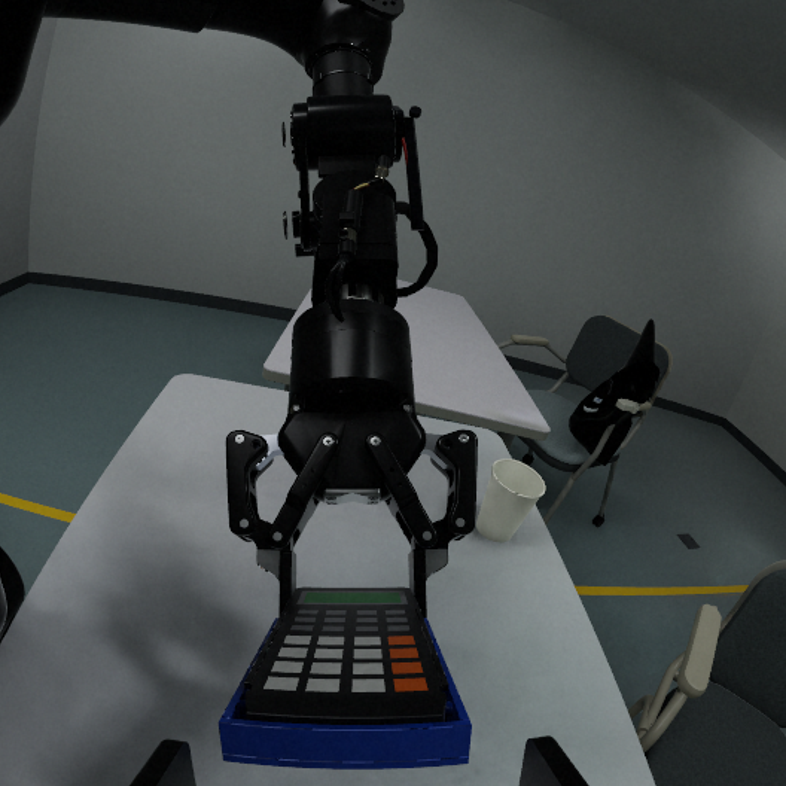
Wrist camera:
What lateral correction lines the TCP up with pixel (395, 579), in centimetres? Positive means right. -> 4.1
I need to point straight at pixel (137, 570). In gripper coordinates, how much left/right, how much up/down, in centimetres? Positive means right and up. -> [-21.6, -3.3]
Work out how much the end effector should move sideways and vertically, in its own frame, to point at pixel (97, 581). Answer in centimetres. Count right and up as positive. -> [-24.9, -4.2]
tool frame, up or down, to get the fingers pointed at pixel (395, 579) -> down
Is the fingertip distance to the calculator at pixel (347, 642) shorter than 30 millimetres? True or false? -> False.
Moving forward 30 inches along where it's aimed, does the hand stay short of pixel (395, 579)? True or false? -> False.
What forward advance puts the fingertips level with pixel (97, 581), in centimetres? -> 29.7
